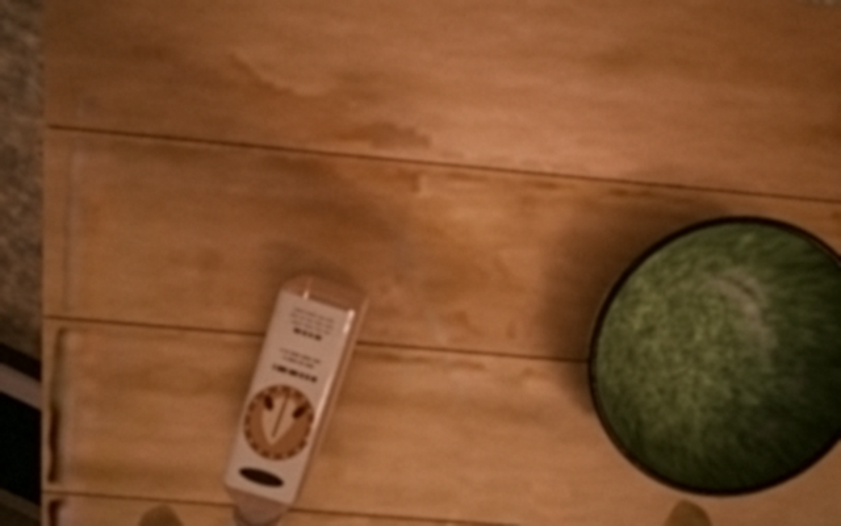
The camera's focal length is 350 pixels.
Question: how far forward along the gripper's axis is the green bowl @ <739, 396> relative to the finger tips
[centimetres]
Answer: 15.6 cm along the approach axis.

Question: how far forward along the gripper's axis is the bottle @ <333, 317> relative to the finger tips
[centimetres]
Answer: 10.7 cm along the approach axis.

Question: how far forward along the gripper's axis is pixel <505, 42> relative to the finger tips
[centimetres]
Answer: 16.6 cm along the approach axis.

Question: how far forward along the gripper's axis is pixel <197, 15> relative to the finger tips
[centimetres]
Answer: 16.3 cm along the approach axis.

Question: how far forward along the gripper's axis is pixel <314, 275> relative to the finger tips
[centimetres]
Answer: 16.3 cm along the approach axis.

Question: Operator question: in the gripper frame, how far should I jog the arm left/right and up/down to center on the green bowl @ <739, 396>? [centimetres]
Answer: The gripper should go 25.9 cm right and 3.6 cm down.

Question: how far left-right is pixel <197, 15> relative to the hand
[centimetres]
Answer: It's 17.0 cm left.

